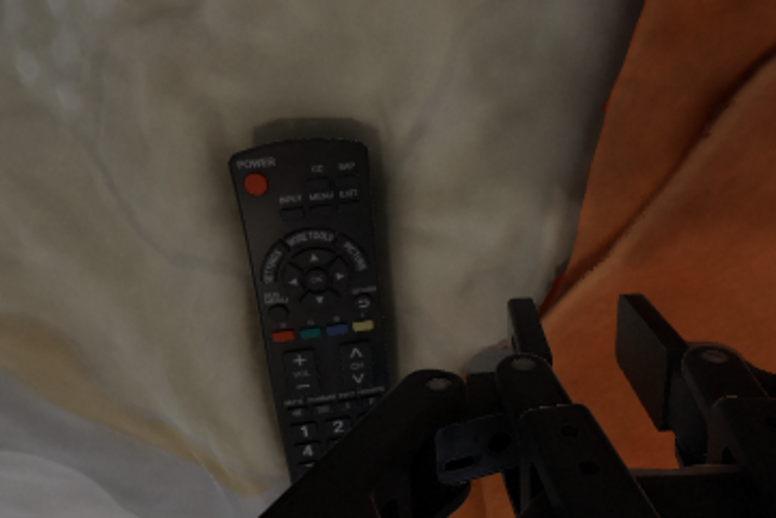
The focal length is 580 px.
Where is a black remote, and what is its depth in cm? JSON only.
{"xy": [327, 334], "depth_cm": 23.4}
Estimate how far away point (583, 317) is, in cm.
22.0
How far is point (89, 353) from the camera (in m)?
0.271
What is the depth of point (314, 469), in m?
0.093
